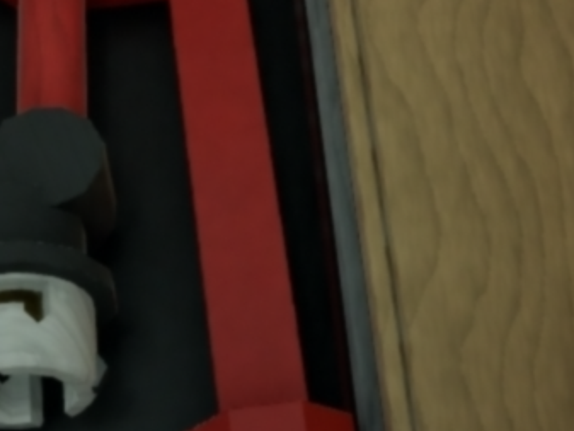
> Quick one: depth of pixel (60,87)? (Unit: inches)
about 10.5 in
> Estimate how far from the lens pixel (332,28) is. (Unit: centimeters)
about 27.1 cm
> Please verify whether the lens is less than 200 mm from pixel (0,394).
no
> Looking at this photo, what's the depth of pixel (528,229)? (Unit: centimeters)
about 24.3 cm
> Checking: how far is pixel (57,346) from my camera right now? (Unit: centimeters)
about 23.5 cm
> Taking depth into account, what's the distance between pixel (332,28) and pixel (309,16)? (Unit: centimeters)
about 0.8 cm
